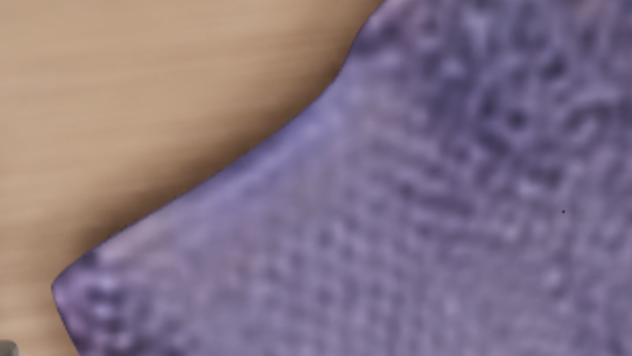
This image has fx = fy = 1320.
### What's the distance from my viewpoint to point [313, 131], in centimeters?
Roughly 19.6 cm from the viewpoint.

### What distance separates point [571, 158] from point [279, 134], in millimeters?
They're about 44 mm apart.

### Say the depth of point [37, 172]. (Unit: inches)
The camera is 8.0 in from point [37, 172].

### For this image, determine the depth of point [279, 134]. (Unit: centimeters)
Looks like 19.6 cm.

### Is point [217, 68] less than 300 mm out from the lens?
Yes.

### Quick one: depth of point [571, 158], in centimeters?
Maybe 19.9 cm.

